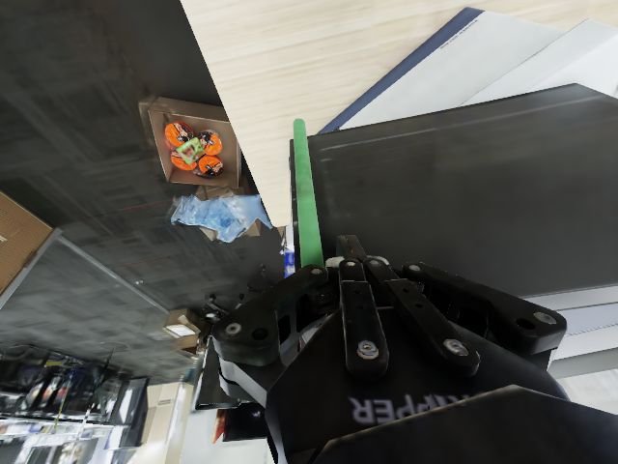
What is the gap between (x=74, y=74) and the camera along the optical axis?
1166mm

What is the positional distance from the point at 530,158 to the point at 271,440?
0.935 ft

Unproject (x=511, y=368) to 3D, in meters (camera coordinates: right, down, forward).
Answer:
(0.059, 0.040, 0.072)

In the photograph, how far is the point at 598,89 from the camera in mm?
306

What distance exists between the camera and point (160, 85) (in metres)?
1.227

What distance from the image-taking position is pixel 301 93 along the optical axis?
57.3 cm

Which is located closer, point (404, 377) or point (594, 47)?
point (404, 377)

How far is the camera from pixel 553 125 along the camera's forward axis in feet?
0.811

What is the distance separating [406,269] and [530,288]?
8.7 centimetres

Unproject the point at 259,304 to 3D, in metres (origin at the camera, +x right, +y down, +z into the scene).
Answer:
(-0.019, 0.028, 0.096)

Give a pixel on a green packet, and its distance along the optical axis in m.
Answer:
[186, 150], 1.378 m

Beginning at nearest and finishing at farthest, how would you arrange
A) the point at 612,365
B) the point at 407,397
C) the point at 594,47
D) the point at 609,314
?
1. the point at 407,397
2. the point at 609,314
3. the point at 594,47
4. the point at 612,365

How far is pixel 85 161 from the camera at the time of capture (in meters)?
1.492

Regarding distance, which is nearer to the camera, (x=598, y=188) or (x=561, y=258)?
(x=561, y=258)

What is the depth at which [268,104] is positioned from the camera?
0.585 m

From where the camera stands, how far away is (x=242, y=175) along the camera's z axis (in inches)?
64.32

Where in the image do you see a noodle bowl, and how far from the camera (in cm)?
[210,136], 135.7 cm

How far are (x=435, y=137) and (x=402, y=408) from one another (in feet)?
0.915

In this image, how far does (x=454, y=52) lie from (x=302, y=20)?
11.29 inches
